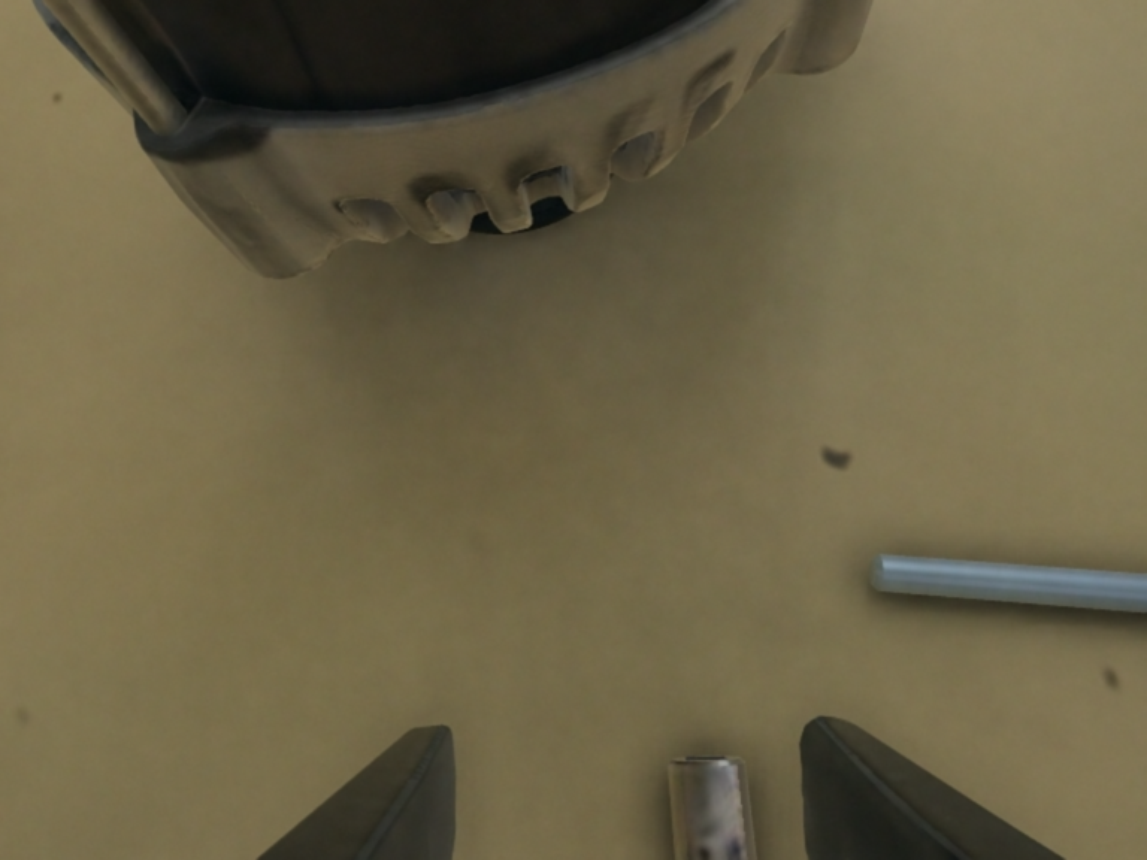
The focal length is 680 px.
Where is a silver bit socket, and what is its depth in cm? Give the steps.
Location: (716, 795)
Endpoints: (672, 812), (749, 805)
Apparent span = √((749 − 672)² + (812 − 805)²) = 77 px
Physical span ≈ 1.2 cm
Distance from the camera = focal length × physical span / apparent span = 680 × 1.2 / 77 = 10.6 cm
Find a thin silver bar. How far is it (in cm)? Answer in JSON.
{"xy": [1071, 587], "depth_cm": 11.3}
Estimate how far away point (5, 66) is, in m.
0.205
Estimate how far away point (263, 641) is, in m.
0.131
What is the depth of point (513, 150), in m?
0.087
